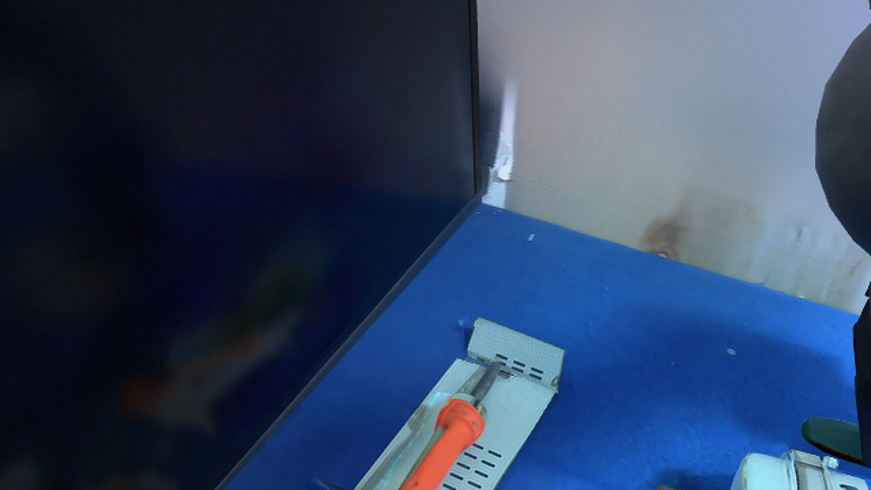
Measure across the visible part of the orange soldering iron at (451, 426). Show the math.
True size: about 3.0 cm
Endpoints: (437, 419), (476, 440)
Size in the image = sqrt((476 - 437)^2 + (440 - 419)^2) = 44 px
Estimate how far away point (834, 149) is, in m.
0.157
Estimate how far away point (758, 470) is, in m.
0.425
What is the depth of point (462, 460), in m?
0.509
